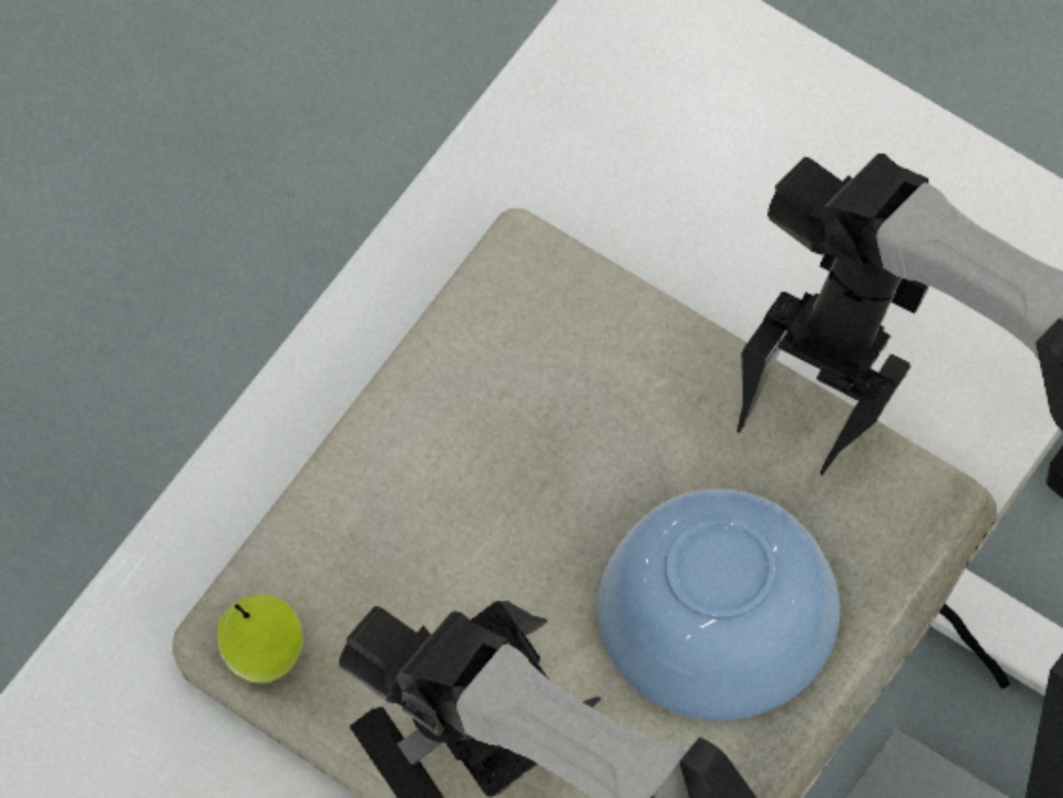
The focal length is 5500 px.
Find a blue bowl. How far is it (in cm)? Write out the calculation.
Pixel: (741, 645)
Endpoints: (636, 525), (801, 689)
Span in pixels = sqrt((801 - 636)^2 + (689 - 525)^2) = 233 px
Actual span: about 19.1 cm
Depth = focal length * actual span / span in pixels = 5500 * 19.1 / 233 = 450.9 cm
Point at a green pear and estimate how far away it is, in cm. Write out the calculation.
Pixel: (247, 647)
Endpoints: (260, 593), (260, 682)
Span in pixels = 682 - 593 = 89 px
Actual span: about 7.3 cm
Depth = focal length * actual span / span in pixels = 5500 * 7.3 / 89 = 451.1 cm
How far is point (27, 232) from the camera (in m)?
5.610
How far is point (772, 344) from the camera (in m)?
4.544
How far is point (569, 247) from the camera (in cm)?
469.8
